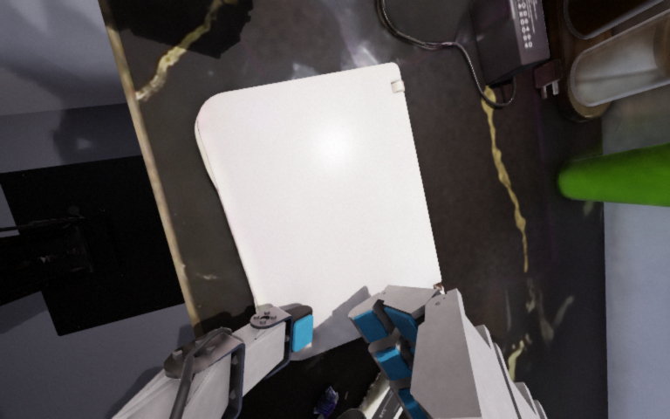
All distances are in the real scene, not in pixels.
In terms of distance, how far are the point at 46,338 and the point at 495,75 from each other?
1.839 metres

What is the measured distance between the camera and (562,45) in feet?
0.874

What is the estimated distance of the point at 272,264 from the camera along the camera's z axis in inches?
7.44

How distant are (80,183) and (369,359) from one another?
0.935m

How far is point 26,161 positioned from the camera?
85.0 centimetres

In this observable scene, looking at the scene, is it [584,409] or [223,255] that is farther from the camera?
[584,409]

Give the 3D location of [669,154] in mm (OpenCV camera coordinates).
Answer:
(355, -58, 208)

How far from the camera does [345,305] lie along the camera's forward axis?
0.676 feet

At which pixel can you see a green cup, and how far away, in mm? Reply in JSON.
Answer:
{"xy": [605, 173], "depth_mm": 250}

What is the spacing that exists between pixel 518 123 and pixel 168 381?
16.92 inches

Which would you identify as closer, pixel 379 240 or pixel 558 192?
pixel 379 240

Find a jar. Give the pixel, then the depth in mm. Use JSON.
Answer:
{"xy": [603, 65], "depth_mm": 247}

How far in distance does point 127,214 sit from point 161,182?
668mm

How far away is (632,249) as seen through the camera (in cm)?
30.5

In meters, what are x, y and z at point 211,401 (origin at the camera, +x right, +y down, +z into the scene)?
(-0.057, 0.089, 0.090)

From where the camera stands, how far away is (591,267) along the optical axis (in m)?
0.331

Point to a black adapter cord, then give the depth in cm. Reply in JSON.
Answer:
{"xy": [405, 36], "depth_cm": 23.0}

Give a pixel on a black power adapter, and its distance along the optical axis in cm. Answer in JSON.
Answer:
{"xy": [512, 31], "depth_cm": 21.6}

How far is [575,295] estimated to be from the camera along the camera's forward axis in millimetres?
327

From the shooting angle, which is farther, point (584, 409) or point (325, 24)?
point (584, 409)

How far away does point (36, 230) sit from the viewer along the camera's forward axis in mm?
576

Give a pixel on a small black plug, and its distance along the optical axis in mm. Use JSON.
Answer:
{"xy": [548, 72], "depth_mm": 260}
